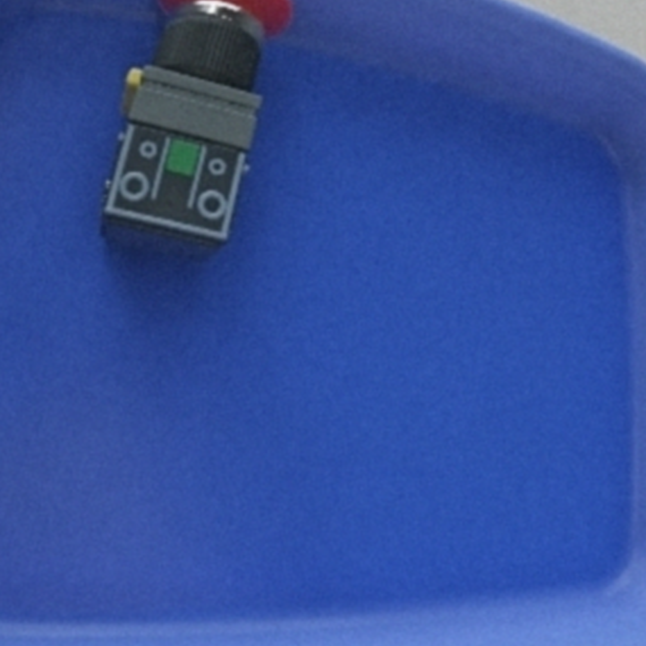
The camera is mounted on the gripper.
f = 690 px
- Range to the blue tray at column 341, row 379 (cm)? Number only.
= 20.0
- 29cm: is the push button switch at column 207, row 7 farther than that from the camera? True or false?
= False
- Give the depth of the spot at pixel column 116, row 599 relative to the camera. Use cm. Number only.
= 16.6
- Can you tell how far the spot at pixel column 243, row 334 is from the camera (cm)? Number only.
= 19.2
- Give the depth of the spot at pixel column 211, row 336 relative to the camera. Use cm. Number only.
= 18.9
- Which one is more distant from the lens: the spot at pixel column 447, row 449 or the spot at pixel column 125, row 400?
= spot at pixel column 447, row 449
